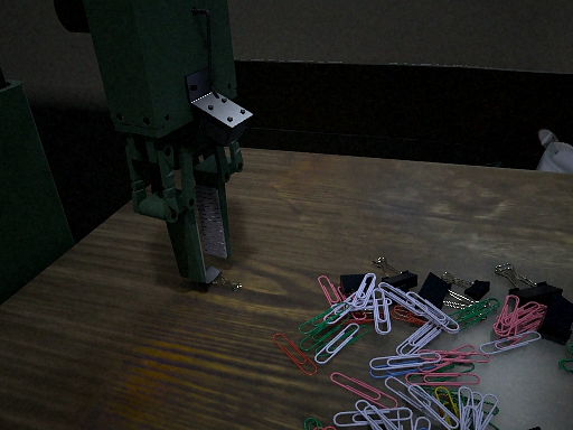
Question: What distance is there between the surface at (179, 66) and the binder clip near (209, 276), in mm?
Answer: 185 millimetres

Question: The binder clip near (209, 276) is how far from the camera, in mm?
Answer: 435 millimetres

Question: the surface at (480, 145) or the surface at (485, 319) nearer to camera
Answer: the surface at (485, 319)

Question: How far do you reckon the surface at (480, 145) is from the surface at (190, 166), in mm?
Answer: 717 millimetres

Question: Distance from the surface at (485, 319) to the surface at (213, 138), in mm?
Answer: 239 millimetres

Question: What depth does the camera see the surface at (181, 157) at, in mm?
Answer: 350 millimetres

